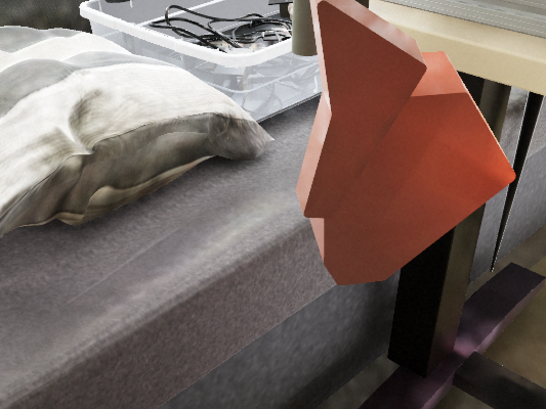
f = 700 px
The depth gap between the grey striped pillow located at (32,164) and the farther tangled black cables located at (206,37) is 57 cm.
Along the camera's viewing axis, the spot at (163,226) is 85 cm out.
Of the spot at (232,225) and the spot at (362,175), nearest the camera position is the spot at (362,175).
